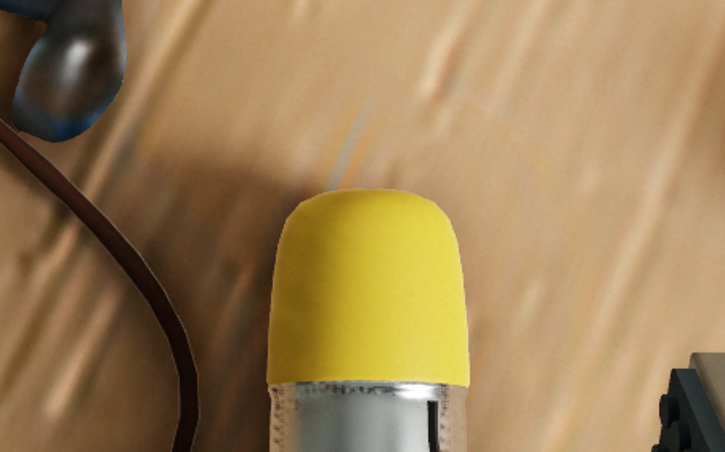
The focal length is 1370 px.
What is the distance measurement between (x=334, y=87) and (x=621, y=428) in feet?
0.237

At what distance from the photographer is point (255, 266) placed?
22.2cm

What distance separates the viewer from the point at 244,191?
8.84 inches

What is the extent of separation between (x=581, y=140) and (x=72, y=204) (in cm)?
8.4

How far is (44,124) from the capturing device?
219mm

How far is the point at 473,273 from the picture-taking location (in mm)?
224

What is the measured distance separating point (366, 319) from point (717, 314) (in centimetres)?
6.7

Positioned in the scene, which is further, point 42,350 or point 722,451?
point 42,350

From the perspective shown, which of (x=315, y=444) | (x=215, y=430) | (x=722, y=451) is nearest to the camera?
(x=722, y=451)

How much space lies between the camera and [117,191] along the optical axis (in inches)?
8.79

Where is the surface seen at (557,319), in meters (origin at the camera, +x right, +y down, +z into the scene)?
(0.031, 0.015, 0.224)

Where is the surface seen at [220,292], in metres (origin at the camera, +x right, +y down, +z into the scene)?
(-0.023, 0.011, 0.221)

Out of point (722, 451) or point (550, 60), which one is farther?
point (550, 60)

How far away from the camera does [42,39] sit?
0.721 ft

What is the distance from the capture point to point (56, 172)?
0.712 ft

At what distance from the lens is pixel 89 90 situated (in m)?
0.217

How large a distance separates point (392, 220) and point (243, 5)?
0.057 metres
